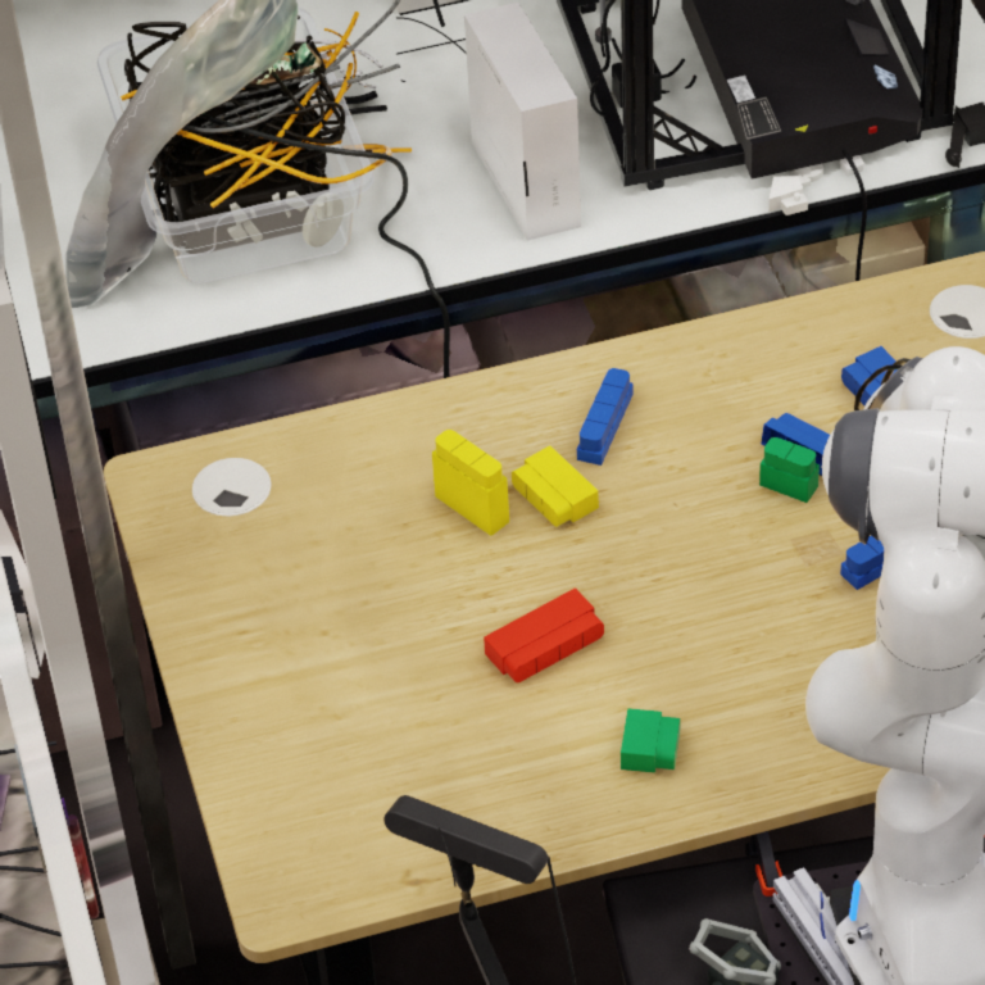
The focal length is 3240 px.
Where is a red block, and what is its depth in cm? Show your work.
Position in the image: (559, 616)
Endpoints: (493, 664), (594, 608)
Size in the image = √((594 − 493)² + (664 − 608)²) = 115 px
Real size ≈ 13.2 cm
Distance from the camera = focal length × real size / size in the image = 3240 × 13.2 / 115 = 371.9 cm
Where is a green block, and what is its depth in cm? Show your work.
Position in the image: (793, 476)
Endpoints: (762, 459), (818, 479)
Size in the image = √((818 − 762)² + (479 − 459)²) = 59 px
Real size ≈ 6.9 cm
Distance from the camera = focal length × real size / size in the image = 3240 × 6.9 / 59 = 378.9 cm
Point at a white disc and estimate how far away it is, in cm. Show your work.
Position in the image: (254, 486)
Endpoints: (193, 485), (269, 485)
Size in the image = 269 − 193 = 76 px
Real size ≈ 9.0 cm
Distance from the camera = focal length × real size / size in the image = 3240 × 9.0 / 76 = 383.7 cm
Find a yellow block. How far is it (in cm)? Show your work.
Position in the image: (553, 476)
Endpoints: (525, 459), (584, 516)
Size in the image = √((584 − 525)² + (516 − 459)²) = 82 px
Real size ≈ 10.0 cm
Distance from the camera = focal length × real size / size in the image = 3240 × 10.0 / 82 = 395.1 cm
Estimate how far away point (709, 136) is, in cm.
418.8
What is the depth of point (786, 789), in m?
3.509
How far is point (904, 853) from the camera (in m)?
3.223
